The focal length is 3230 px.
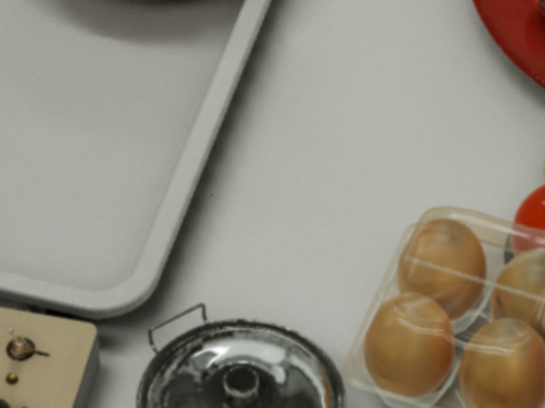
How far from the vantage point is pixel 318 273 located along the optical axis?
1.632m

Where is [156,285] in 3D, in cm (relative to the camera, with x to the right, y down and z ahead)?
(-5.7, 4.0, 159.6)

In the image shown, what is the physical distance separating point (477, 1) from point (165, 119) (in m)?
0.179

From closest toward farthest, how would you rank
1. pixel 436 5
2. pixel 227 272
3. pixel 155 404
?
pixel 155 404, pixel 227 272, pixel 436 5

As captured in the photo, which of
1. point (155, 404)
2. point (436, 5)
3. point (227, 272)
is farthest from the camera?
point (436, 5)

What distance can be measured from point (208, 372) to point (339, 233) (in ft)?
0.478

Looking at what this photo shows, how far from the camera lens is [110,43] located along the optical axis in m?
1.727

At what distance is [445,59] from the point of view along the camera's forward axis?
1726mm

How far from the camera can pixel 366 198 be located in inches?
65.49

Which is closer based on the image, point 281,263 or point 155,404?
point 155,404

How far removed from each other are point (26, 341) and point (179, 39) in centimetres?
23.6

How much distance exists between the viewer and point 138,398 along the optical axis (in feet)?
5.031

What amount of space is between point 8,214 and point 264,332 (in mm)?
170

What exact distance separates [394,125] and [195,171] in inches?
4.81

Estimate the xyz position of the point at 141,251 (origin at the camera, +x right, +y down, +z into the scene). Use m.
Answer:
(-0.066, 0.024, 1.634)

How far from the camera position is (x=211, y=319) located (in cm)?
161.3

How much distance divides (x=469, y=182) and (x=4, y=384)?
27.8 centimetres

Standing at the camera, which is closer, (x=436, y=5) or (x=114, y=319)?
(x=114, y=319)

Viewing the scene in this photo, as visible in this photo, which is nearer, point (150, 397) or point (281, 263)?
point (150, 397)

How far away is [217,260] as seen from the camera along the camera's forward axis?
163.7cm

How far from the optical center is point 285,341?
1.553m

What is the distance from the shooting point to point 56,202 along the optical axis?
65.16 inches

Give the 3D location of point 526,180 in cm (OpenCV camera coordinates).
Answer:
(13.2, -1.2, 167.1)
